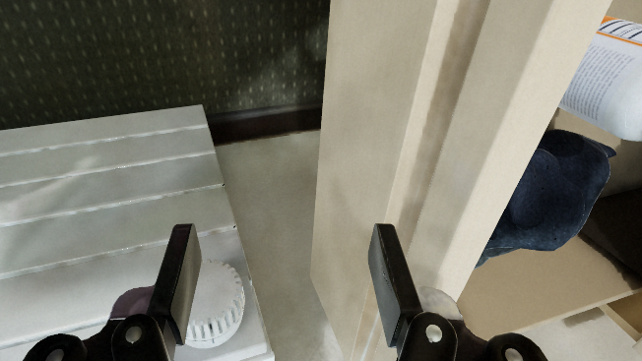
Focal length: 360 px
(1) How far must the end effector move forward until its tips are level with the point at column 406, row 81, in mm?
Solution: 40mm forward.
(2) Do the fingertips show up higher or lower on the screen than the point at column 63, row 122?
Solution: The fingertips are lower in the picture.
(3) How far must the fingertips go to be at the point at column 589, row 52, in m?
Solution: About 0.180m from the point at column 589, row 52.
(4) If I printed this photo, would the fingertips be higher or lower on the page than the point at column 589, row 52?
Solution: In the photo, the fingertips appear lower than the point at column 589, row 52.
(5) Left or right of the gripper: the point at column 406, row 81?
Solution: Looks like right.
